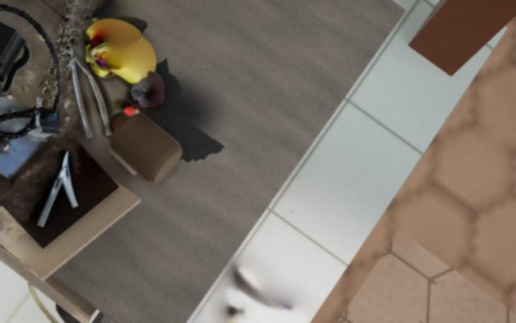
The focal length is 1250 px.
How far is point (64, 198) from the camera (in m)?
1.749
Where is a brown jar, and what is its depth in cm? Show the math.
Location: (148, 162)
Edge pixels: (112, 116), (171, 170)
Apparent size = √((171 − 112)² + (170 − 116)²) = 80 px
True size ≈ 11.4 cm
Depth = focal length × true size / apparent size = 1250 × 11.4 / 80 = 178.1 cm
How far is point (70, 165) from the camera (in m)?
1.761
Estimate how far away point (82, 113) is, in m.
1.809
